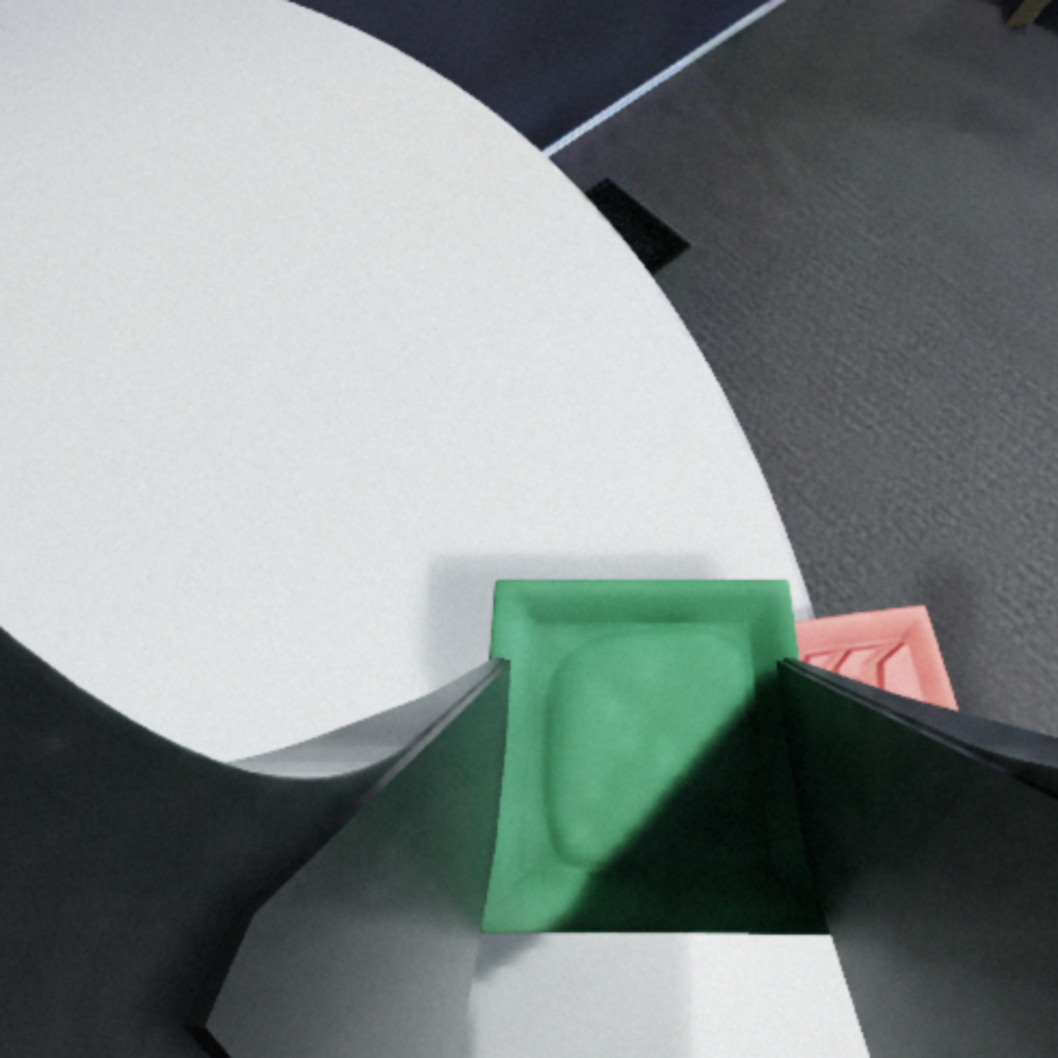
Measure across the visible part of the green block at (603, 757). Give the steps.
True size ≈ 4.7 cm
Opposite edges: (504, 757), (787, 757)
Apparent size = 787 - 504 = 283 px
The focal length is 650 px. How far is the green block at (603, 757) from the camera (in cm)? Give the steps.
Depth = focal length × true size / apparent size = 650 × 4.7 / 283 = 10.8 cm
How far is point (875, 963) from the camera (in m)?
0.078
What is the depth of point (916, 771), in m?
0.068
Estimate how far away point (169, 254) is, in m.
0.304
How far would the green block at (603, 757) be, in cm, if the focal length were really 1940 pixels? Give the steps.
Depth = focal length × true size / apparent size = 1940 × 4.7 / 283 = 32.2 cm
